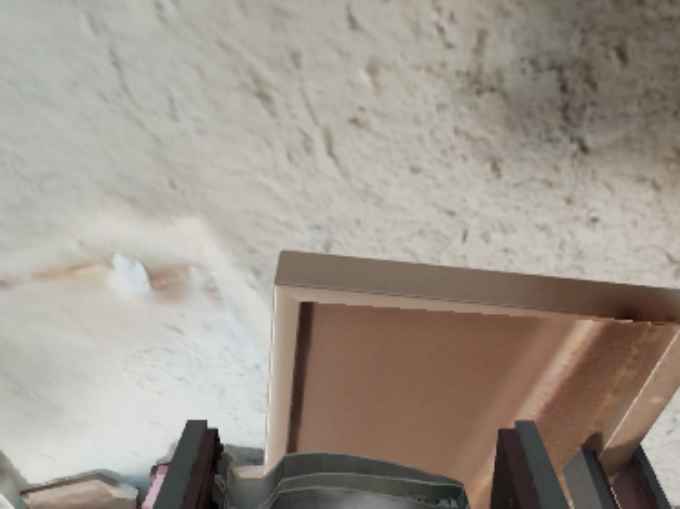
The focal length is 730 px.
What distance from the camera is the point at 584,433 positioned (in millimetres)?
259

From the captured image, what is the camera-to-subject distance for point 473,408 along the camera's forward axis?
25.3 cm

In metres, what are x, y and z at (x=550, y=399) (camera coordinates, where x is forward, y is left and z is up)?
(0.247, -0.073, -0.051)

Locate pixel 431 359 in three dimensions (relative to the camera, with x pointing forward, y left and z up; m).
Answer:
(0.237, -0.031, -0.035)

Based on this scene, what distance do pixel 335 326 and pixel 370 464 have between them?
0.107m

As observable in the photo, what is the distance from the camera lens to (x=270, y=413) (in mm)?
251

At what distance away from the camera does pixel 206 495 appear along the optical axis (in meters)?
0.115

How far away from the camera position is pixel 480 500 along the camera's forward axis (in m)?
0.296

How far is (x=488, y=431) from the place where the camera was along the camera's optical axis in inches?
10.32

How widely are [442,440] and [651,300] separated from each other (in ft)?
0.312

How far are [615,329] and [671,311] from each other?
18 millimetres

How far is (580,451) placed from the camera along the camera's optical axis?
0.853ft

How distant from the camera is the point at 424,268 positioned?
21.7 centimetres

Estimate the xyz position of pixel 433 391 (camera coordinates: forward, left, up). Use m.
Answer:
(0.248, -0.033, -0.048)

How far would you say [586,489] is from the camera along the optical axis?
25.7 cm

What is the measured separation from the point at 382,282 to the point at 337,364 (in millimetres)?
44
